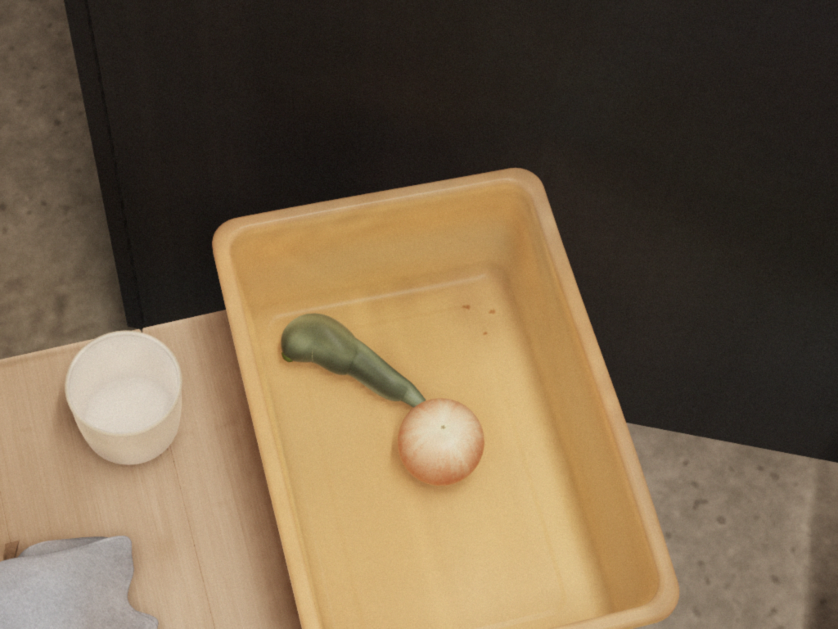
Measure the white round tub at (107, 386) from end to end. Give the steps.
Actual span ~ 11.2 cm
Endpoints: (102, 335), (155, 457)
Span in pixels = sqrt((155 - 102)**2 + (457 - 335)**2) = 133 px
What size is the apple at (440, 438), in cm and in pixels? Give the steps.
Actual span ~ 7.2 cm
Endpoints: (440, 398), (440, 485)
Span in pixels = 485 - 398 = 87 px
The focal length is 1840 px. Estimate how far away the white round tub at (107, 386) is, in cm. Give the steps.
Distance from the camera = focal length * actual span / span in pixels = 1840 * 11.2 / 133 = 154.9 cm
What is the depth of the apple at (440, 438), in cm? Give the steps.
Distance from the camera = focal length * actual span / span in pixels = 1840 * 7.2 / 87 = 152.3 cm
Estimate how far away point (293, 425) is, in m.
1.57
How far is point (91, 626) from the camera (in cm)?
146.0
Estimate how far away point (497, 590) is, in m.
1.52
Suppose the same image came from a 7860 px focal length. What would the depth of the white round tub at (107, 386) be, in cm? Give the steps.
Distance from the camera = focal length * actual span / span in pixels = 7860 * 11.2 / 133 = 661.9 cm
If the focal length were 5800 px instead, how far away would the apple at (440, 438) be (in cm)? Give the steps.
Distance from the camera = focal length * actual span / span in pixels = 5800 * 7.2 / 87 = 480.0 cm
